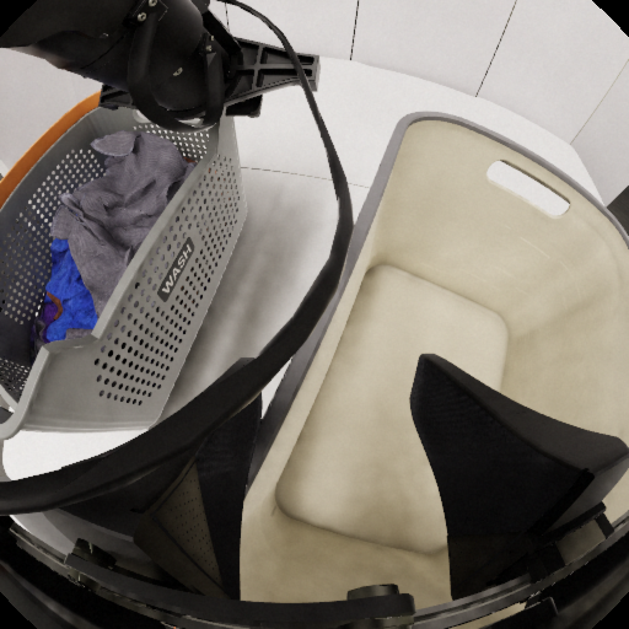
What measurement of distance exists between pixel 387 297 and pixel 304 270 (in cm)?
10.6

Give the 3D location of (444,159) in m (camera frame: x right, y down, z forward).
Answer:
(0.106, -0.127, 0.197)

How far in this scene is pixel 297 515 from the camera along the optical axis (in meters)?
0.247

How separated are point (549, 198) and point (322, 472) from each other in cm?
68.6

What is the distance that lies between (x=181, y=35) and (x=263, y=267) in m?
0.285

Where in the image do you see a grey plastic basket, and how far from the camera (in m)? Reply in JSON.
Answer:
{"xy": [68, 399], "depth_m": 0.134}

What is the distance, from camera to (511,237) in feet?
0.758

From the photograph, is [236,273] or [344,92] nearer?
[236,273]

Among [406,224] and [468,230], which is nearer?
[468,230]

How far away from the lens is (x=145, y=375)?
0.224 metres

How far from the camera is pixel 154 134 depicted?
288mm

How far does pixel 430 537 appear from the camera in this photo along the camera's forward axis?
23.8 cm

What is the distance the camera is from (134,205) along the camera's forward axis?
27.5cm

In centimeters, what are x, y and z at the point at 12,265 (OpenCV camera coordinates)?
(-37.5, -6.0, 21.4)

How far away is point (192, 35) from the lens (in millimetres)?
77

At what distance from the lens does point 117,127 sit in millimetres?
277

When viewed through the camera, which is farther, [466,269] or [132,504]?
[466,269]

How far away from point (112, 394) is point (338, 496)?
23.3 cm
